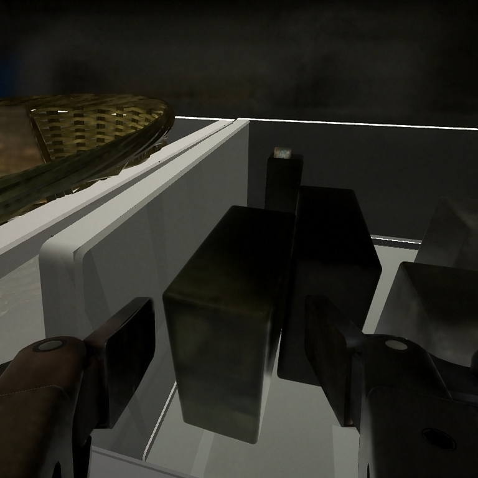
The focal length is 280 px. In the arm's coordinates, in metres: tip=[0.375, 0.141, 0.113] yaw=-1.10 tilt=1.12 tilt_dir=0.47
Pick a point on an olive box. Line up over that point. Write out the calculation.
Olive box: at (210, 344)
Spot straight below the gripper: (233, 435)
Offset right in the image ≈ -0.009 m
Offset up in the image ≈ 0.001 m
Image right, in the arm's axes = (cos(yaw), sin(yaw)) = (cos(-1.10), sin(-1.10)) = (0.454, -0.891)
Image up, in the arm's axes = (-sin(yaw), cos(yaw)) = (0.891, 0.454)
Move = offset right * image right + offset up * image up = -0.009 * (0.454, -0.891) + 0.001 * (0.891, 0.454) = (-0.003, 0.008) m
Target = tip + move = (0.375, 0.141) + (-0.003, 0.008) = (0.372, 0.149) m
Length of the move = sqrt((-0.003)^2 + 0.008^2) = 0.009 m
Already lined up (within 0.02 m)? 0.009 < 0.02, so yes
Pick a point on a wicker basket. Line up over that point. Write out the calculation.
Wicker basket: at (137, 144)
Spot straight below the gripper: (233, 435)
Offset right in the image ≈ -0.043 m
Offset up in the image ≈ 0.060 m
Image right, in the arm's axes = (cos(yaw), sin(yaw)) = (cos(-1.10), sin(-1.10)) = (0.454, -0.891)
Image up, in the arm's axes = (-sin(yaw), cos(yaw)) = (0.891, 0.454)
Move = offset right * image right + offset up * image up = -0.043 * (0.454, -0.891) + 0.060 * (0.891, 0.454) = (0.034, 0.066) m
Target = tip + move = (0.375, 0.141) + (0.034, 0.066) = (0.409, 0.207) m
Length of the move = sqrt(0.034^2 + 0.066^2) = 0.074 m
Already lined up (within 0.02 m)? 0.074 >= 0.02, so no
